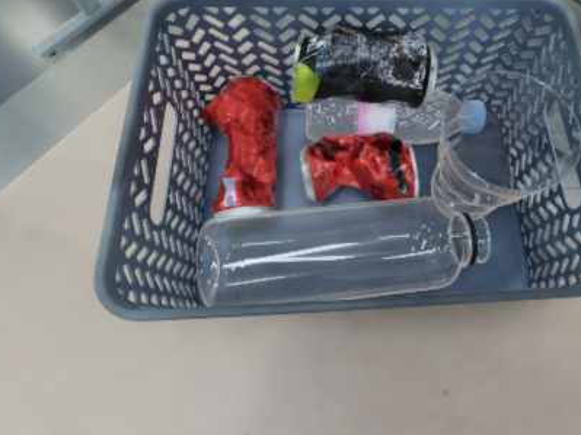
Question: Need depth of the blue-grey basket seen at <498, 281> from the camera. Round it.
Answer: Roughly 31 cm from the viewpoint.

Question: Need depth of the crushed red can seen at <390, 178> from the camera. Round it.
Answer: Roughly 31 cm from the viewpoint.

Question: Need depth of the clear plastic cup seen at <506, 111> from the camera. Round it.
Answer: Roughly 27 cm from the viewpoint.

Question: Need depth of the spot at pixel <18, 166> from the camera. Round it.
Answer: Roughly 144 cm from the viewpoint.

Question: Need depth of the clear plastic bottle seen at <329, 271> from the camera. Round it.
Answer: Roughly 26 cm from the viewpoint.

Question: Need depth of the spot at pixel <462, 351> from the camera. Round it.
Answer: Roughly 30 cm from the viewpoint.

